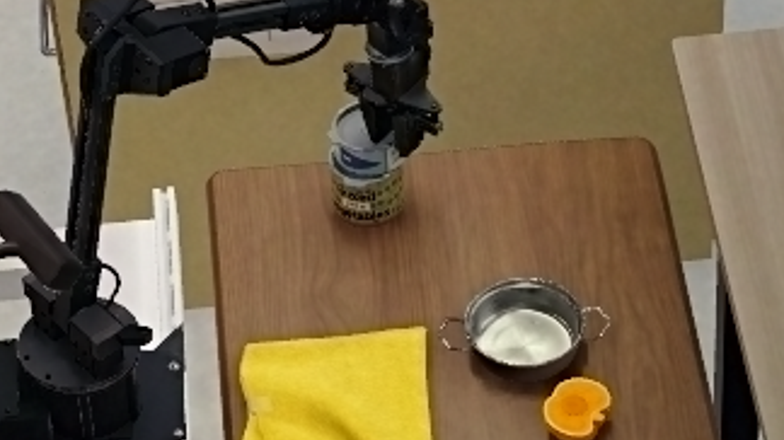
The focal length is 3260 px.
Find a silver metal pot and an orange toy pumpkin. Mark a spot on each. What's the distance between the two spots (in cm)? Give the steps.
Silver metal pot: at (521, 339), depth ≈ 269.5 cm
Orange toy pumpkin: at (577, 417), depth ≈ 259.3 cm
Offset in the image plane ≈ 6.4 cm
Depth offset = 269.5 - 259.3 = 10.2 cm
Straight-line distance = √(offset in the image plane² + depth offset²) = √(6.4² + 10.2²) = 12.0 cm
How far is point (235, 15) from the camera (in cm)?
252.6
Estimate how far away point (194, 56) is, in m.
2.450
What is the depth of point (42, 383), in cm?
260.4
